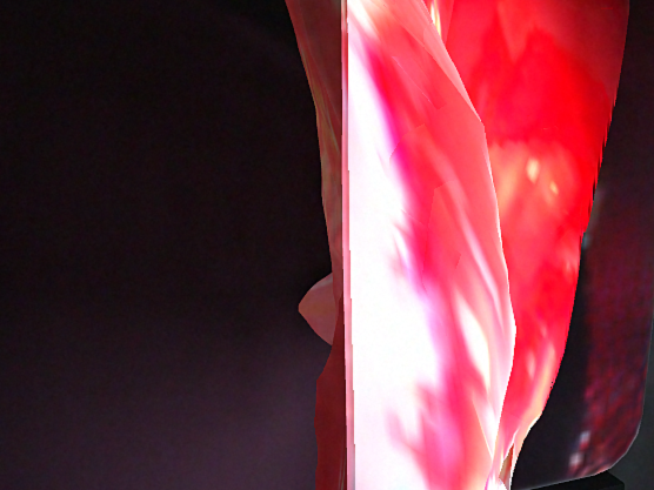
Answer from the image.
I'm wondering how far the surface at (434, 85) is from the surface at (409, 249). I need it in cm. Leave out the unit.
3
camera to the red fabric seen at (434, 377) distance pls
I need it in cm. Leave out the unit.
8
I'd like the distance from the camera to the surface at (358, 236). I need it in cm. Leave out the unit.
8
